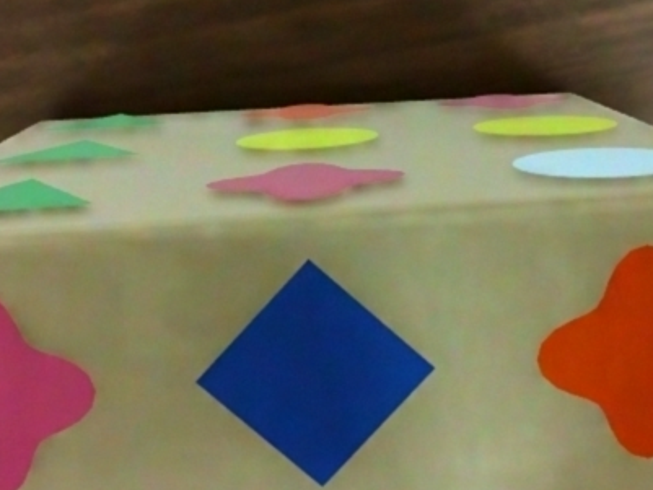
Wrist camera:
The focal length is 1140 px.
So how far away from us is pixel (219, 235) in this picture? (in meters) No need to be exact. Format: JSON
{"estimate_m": 0.06}
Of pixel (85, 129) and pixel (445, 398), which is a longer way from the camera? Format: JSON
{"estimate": "pixel (85, 129)"}
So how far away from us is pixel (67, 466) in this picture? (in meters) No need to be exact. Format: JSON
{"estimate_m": 0.07}
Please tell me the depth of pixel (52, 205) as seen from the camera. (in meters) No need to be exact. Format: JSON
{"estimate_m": 0.07}
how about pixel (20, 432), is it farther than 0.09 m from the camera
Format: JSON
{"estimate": false}
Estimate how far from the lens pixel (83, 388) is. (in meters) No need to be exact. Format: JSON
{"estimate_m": 0.06}
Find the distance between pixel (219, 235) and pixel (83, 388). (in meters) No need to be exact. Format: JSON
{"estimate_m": 0.01}
